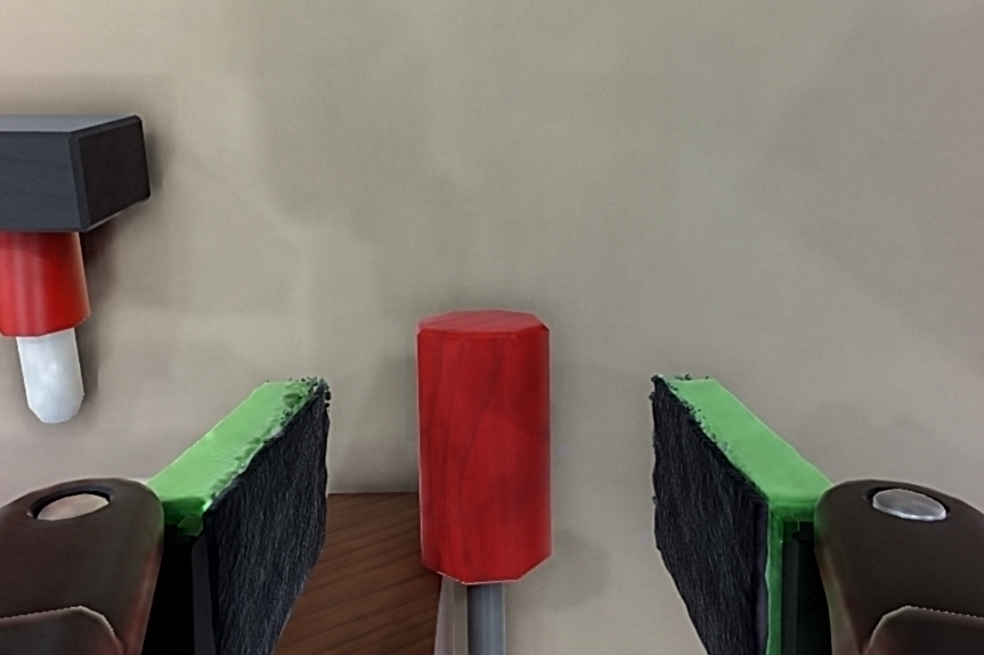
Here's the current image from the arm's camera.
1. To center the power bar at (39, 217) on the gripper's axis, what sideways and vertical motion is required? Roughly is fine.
Move 7 centimeters to the left and 3 centimeters up.
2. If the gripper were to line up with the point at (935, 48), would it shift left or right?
My answer: right.
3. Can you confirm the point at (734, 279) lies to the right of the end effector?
yes
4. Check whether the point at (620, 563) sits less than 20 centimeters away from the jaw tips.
yes
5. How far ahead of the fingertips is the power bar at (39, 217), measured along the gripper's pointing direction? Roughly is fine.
About 2 centimeters along the axis.
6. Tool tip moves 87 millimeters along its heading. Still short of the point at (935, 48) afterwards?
no
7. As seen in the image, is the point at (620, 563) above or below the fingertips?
In the image, the point at (620, 563) is below the fingertips.
